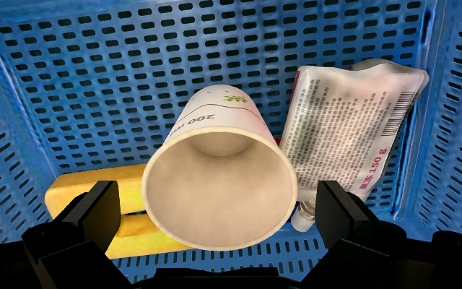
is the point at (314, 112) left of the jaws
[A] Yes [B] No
[B]
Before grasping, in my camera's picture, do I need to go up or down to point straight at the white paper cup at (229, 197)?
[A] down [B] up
[A]
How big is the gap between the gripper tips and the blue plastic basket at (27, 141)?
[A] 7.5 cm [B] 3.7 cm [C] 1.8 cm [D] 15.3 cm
[D]
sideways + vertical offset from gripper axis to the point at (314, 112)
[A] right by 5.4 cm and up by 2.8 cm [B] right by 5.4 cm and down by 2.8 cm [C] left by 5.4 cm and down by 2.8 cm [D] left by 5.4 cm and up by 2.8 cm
[A]
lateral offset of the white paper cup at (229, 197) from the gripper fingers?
Right by 0.6 cm
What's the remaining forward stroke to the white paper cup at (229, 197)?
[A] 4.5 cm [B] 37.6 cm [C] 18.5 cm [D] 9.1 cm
[A]
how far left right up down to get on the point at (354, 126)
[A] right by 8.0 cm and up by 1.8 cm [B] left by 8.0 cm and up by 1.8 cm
[A]
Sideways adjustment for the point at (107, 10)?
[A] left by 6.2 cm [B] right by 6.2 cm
[A]
